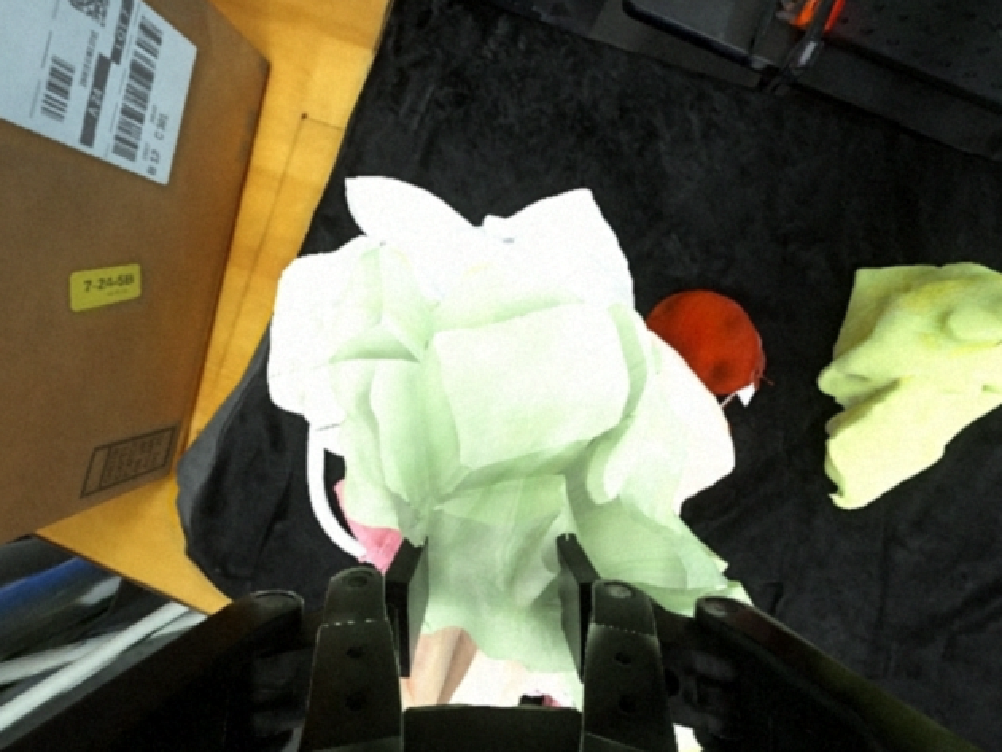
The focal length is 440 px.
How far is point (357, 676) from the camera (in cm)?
6.1
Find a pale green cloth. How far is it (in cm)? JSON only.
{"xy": [557, 410], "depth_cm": 13.7}
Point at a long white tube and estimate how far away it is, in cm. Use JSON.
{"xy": [170, 611], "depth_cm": 78.8}
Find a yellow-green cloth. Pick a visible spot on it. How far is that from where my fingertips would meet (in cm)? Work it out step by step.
Where the fingertips would meet: pixel (492, 561), depth: about 14.3 cm
Yellow-green cloth: pixel (923, 361), depth: about 30.0 cm
Ahead = object depth - fingertip depth = 30.0 - 14.3 = 15.7 cm
Right of the fingertips: about 29.3 cm
Down from the fingertips: about -4.9 cm
Distance = sqrt(ahead^2 + right^2 + down^2) = sqrt(15.7^2 + 29.3^2 + (-4.9)^2) = 33.6 cm
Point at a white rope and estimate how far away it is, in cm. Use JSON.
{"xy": [315, 498], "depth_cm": 37.6}
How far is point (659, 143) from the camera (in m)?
0.378
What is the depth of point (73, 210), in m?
0.272
